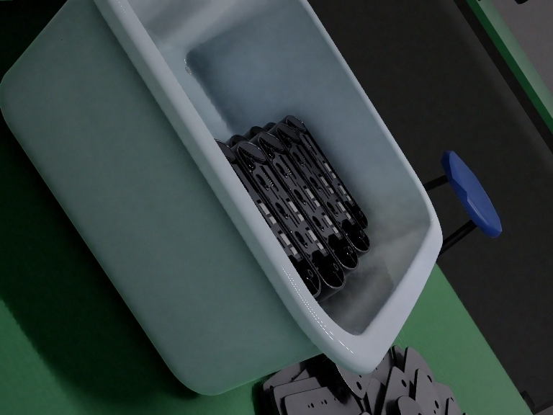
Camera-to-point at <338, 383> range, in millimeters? 518 mm.
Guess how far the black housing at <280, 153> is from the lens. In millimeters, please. Approximately 507 mm.
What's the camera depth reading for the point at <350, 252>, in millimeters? That's 489 mm.
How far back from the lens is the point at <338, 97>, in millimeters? That's 605 mm.
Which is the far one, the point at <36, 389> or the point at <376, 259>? The point at <376, 259> is the farther one.
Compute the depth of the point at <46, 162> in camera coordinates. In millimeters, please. 387 mm from the camera.
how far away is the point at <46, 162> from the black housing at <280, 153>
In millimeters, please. My estimate is 153 mm.
